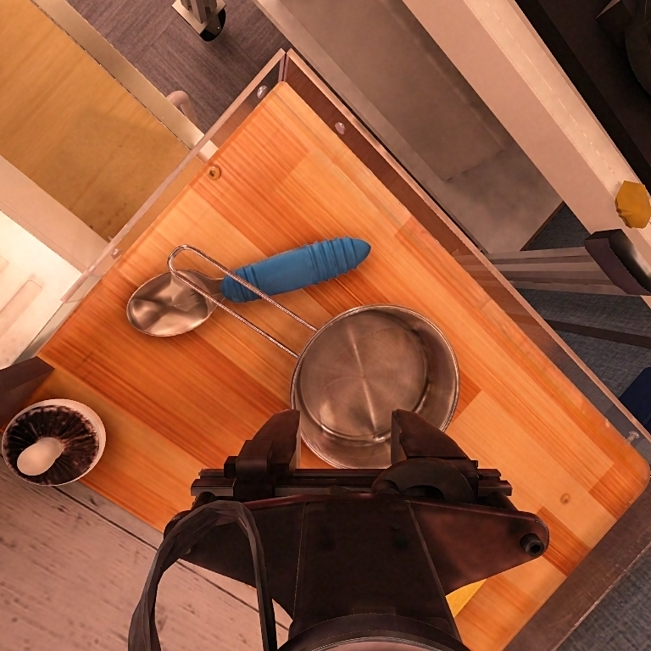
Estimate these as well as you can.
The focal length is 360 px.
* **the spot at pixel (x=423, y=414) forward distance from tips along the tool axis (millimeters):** 73
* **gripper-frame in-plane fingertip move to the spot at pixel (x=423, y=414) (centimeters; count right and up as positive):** [+6, -2]
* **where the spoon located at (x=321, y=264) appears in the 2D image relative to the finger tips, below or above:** above
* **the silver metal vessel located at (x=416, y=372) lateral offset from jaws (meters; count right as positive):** +0.05
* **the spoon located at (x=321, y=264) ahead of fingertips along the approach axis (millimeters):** 54
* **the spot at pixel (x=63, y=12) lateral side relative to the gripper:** left
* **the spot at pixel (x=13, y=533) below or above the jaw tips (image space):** below
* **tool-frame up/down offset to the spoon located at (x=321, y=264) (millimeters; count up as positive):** +74
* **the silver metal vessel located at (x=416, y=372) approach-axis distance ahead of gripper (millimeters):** 80
